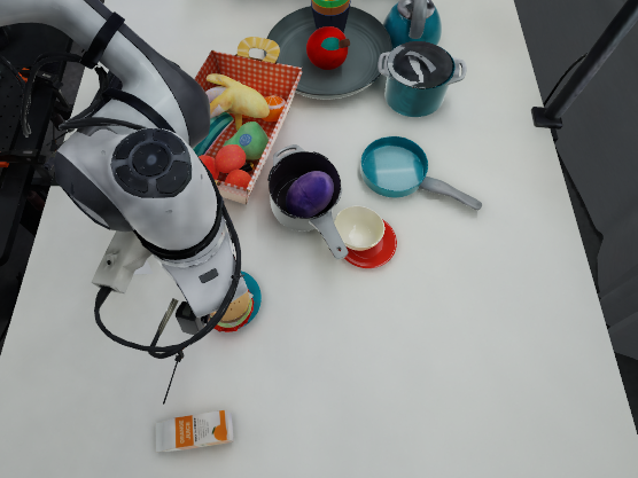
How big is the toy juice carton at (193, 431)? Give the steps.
Physical span ≈ 10.6 cm
Opposite edges: (156, 437), (232, 425)
Span in pixels = √((232 - 156)² + (437 - 425)²) = 77 px
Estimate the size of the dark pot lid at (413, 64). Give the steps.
Physical span ≈ 11.2 cm
Opposite edges: (386, 64), (451, 64)
Span in pixels = 451 - 386 = 65 px
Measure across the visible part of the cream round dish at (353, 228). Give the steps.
Physical span ≈ 7.4 cm
Opposite edges: (350, 206), (371, 247)
Span in pixels = √((371 - 350)² + (247 - 206)²) = 46 px
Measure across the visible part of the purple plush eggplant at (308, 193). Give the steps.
Physical span ≈ 6.2 cm
Opposite edges: (296, 181), (323, 208)
Span in pixels = √((323 - 296)² + (208 - 181)²) = 38 px
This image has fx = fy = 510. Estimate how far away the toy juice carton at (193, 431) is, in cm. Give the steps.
Depth = focal length · physical span / span in pixels = 510 · 10.6 / 77 = 70.2 cm
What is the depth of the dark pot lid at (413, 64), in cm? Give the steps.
Depth = focal length · physical span / span in pixels = 510 · 11.2 / 65 = 87.9 cm
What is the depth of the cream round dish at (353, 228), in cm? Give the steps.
Depth = focal length · physical span / span in pixels = 510 · 7.4 / 46 = 82.0 cm
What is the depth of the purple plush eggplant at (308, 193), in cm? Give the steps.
Depth = focal length · physical span / span in pixels = 510 · 6.2 / 38 = 83.2 cm
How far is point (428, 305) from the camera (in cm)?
77.1
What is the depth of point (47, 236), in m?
0.886
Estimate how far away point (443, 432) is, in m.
0.684
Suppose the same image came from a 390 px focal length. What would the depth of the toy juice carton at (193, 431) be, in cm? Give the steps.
Depth = focal length · physical span / span in pixels = 390 · 10.6 / 77 = 53.7 cm
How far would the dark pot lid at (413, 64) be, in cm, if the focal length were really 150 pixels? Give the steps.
Depth = focal length · physical span / span in pixels = 150 · 11.2 / 65 = 25.8 cm
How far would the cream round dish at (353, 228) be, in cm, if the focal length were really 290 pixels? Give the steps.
Depth = focal length · physical span / span in pixels = 290 · 7.4 / 46 = 46.7 cm
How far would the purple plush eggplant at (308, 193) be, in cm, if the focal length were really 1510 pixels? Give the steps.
Depth = focal length · physical span / span in pixels = 1510 · 6.2 / 38 = 246.4 cm
